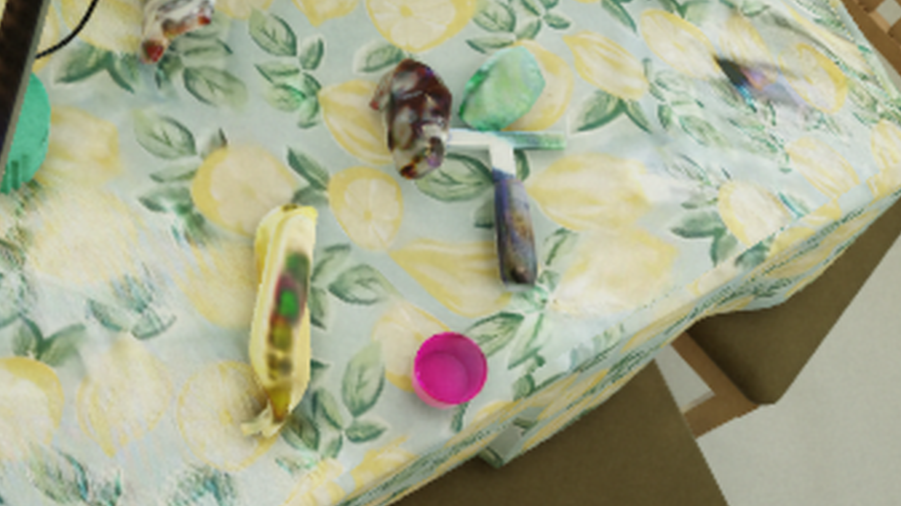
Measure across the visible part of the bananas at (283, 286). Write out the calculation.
Physical size ≈ 17.9 cm
Endpoints: (272, 433), (290, 203)
Size in pixels = √((290 − 272)² + (433 − 203)²) = 231 px
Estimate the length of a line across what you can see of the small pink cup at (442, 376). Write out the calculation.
Physical size ≈ 6.1 cm
Endpoints: (421, 398), (475, 344)
Size in pixels = √((475 − 421)² + (398 − 344)²) = 76 px
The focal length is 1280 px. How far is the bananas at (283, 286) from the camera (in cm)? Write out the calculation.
Distance from the camera = focal length × physical size ÷ size in pixels = 1280 × 17.9 ÷ 231 = 99.2 cm
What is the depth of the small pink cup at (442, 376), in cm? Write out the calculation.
Distance from the camera = focal length × physical size ÷ size in pixels = 1280 × 6.1 ÷ 76 = 102.7 cm
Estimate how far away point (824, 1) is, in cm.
121.5
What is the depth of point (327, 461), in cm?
96.2
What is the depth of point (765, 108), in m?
1.162
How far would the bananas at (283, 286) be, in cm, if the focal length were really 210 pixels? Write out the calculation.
Distance from the camera = focal length × physical size ÷ size in pixels = 210 × 17.9 ÷ 231 = 16.3 cm
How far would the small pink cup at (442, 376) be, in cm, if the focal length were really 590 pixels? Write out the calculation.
Distance from the camera = focal length × physical size ÷ size in pixels = 590 × 6.1 ÷ 76 = 47.4 cm
